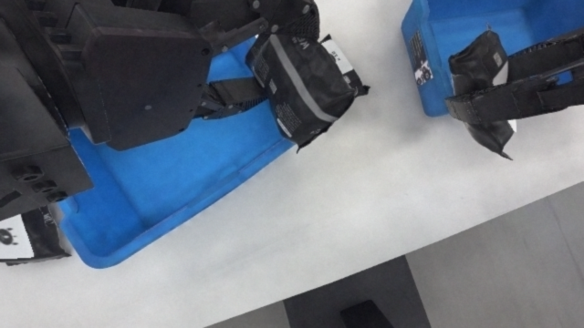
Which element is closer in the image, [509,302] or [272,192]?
[272,192]

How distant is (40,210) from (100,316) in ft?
0.577

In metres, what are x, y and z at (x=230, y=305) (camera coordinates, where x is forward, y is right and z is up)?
(0.283, -0.095, -0.218)

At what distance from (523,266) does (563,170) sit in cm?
130.2

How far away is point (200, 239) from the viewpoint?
0.953 ft

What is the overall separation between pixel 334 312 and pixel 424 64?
35.11 inches

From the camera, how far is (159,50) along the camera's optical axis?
6.9 cm

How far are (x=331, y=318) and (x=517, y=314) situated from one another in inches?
47.76

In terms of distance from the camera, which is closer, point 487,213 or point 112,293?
point 112,293

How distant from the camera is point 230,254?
0.291 metres

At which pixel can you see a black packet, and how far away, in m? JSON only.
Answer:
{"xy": [478, 64], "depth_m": 0.183}

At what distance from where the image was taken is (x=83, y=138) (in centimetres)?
28.4

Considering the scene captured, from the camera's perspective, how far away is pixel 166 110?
102 mm

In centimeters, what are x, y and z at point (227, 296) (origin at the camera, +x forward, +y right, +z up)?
(28.4, -9.9, -20.5)

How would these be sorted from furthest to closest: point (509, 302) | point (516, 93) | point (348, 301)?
1. point (509, 302)
2. point (348, 301)
3. point (516, 93)

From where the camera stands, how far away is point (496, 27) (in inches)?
14.34

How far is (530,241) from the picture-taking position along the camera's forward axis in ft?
3.668

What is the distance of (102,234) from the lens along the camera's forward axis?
9.02 inches
